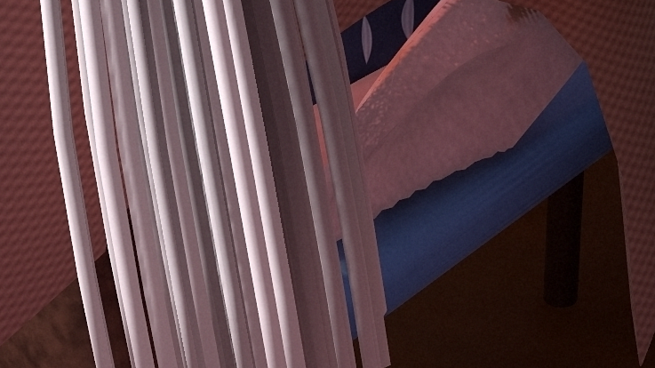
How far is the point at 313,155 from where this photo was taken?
415mm

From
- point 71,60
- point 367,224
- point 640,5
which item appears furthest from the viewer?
point 640,5

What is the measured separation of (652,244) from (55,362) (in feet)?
1.143

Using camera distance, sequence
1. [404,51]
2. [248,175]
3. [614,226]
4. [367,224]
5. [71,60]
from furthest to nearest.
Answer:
[614,226]
[404,51]
[71,60]
[367,224]
[248,175]

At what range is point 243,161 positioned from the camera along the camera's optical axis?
39.9 cm

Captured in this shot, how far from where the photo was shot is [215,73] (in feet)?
1.290

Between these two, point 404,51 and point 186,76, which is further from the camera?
point 404,51

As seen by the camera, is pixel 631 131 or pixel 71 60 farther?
pixel 631 131

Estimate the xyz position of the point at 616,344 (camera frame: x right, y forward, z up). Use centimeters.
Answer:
(22.3, 150.5, -12.4)

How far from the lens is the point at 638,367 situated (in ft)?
4.835

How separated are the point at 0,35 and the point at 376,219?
30.5 centimetres

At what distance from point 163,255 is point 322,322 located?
39 millimetres

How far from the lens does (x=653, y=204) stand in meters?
0.973

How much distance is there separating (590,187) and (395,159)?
2.771 ft

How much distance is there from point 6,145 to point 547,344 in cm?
91.3

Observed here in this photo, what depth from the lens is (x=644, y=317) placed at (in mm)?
976

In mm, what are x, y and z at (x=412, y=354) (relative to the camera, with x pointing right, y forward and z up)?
(67, 1530, -134)

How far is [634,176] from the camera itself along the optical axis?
3.148ft

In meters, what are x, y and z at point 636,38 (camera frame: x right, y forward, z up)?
(0.151, 0.953, 0.071)

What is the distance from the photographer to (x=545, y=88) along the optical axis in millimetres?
947

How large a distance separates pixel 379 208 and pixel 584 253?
746 millimetres

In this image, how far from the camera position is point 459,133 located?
3.054 feet

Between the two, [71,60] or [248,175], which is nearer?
[248,175]
